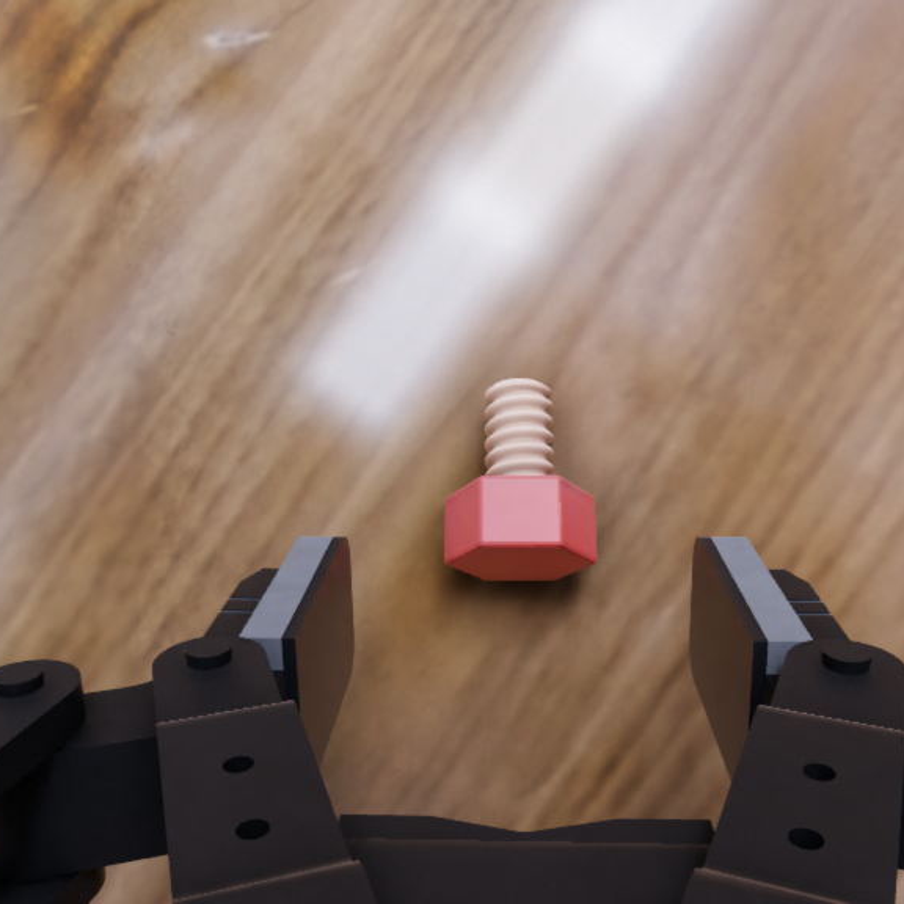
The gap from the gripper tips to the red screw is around 19 millimeters.
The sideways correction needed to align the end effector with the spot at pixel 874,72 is 66 millimeters right.
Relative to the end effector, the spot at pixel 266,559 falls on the left.
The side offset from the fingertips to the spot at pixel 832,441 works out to 57 millimeters right.
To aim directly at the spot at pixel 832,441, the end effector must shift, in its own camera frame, up.
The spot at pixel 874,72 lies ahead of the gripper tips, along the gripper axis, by 76 millimeters.
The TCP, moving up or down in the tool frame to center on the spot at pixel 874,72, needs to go 78 millimeters up.
